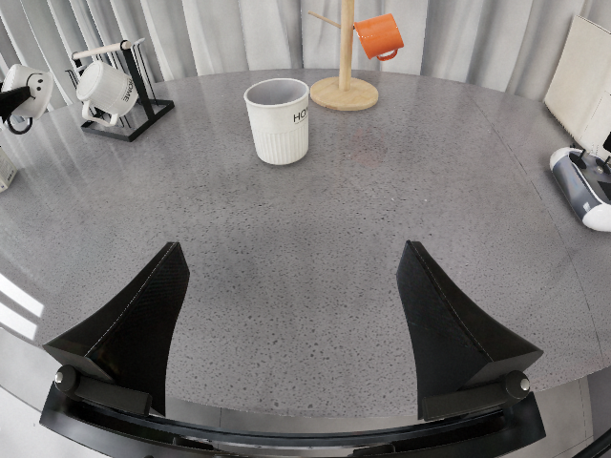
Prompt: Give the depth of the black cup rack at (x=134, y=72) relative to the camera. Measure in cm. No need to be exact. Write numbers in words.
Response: forty centimetres

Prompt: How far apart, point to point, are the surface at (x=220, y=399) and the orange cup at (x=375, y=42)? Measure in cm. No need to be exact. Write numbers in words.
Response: fifty-two centimetres

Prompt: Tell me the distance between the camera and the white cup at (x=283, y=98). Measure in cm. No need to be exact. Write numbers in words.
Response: thirty-eight centimetres

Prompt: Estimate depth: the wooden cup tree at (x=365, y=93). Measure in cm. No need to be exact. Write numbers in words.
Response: forty-nine centimetres

